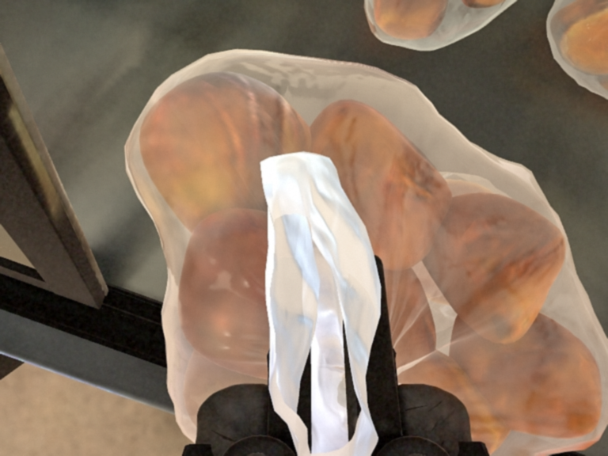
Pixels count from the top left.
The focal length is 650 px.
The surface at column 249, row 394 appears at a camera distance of 103 millimeters.
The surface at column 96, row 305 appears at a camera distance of 416 millimeters.
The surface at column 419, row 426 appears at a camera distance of 99 millimeters.
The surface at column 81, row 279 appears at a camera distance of 357 millimeters.
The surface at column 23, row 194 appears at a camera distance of 244 millimeters.
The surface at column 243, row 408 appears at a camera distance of 102 millimeters.
